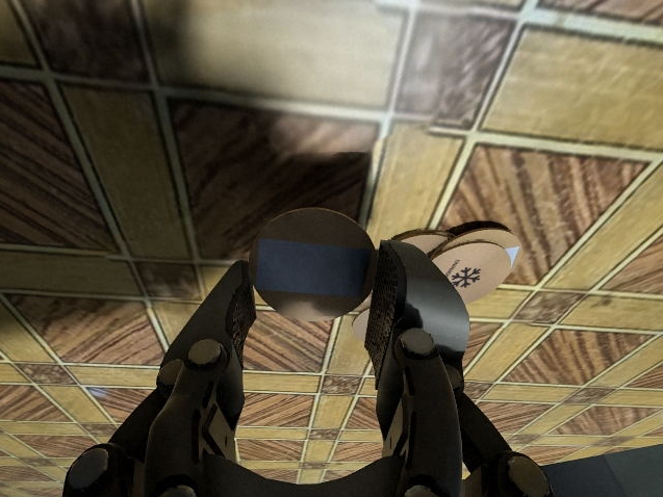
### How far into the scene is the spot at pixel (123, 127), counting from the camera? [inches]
4.7 in

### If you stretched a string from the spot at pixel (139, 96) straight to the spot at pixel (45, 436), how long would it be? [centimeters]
44.8 cm

